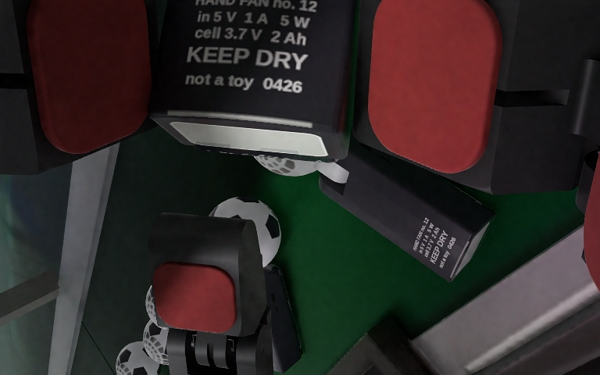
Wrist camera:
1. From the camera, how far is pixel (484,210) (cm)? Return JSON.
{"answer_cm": 36.5}
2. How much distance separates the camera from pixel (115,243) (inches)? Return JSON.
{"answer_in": 34.7}
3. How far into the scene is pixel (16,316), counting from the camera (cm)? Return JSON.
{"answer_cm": 113.6}
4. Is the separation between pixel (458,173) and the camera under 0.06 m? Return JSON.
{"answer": false}
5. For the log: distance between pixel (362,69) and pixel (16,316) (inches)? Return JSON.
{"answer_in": 45.4}
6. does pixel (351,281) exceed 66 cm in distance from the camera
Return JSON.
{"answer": false}
